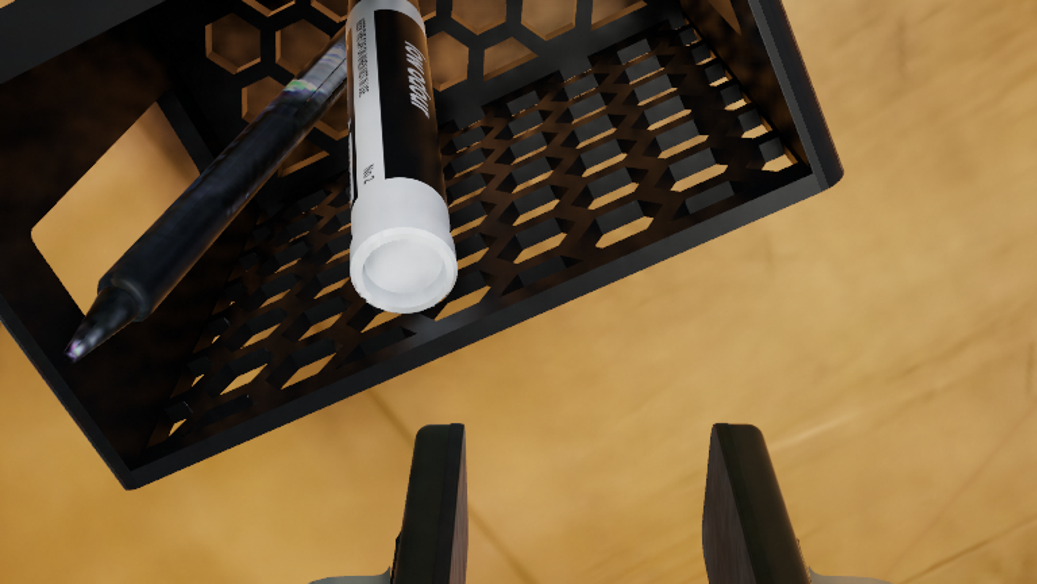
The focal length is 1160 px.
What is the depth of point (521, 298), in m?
0.188
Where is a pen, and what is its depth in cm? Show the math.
Pixel: (259, 156)
Endpoints: (193, 181), (232, 220)
Apparent size = √((232 - 193)² + (220 - 181)²) = 55 px
True size ≈ 1.1 cm
Distance from the camera = focal length × true size / apparent size = 1160 × 1.1 / 55 = 23.2 cm
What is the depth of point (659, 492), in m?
0.365
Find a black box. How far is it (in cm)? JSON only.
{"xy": [60, 62], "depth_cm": 23.7}
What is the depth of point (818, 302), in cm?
33.9
